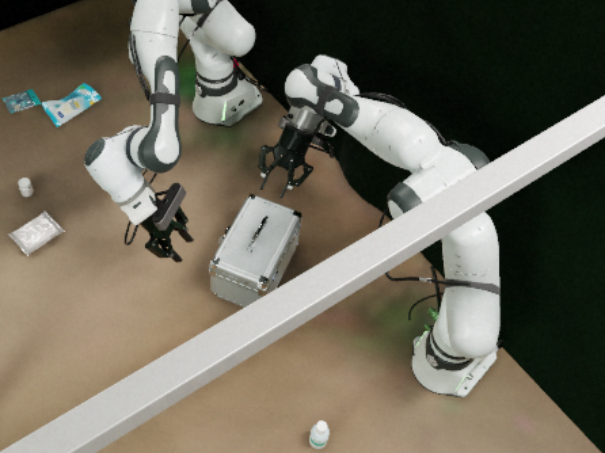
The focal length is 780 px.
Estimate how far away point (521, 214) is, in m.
1.77
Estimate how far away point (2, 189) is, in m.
2.23
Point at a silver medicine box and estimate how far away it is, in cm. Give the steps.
Pixel: (259, 251)
Opposite edges: (229, 300), (277, 203)
Span in pixels = √((277 - 229)² + (300 - 203)²) = 108 px
True span ≈ 28.4 cm
Depth = focal length · true span / span in pixels = 780 · 28.4 / 108 = 205.1 cm
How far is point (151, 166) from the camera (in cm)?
173.0
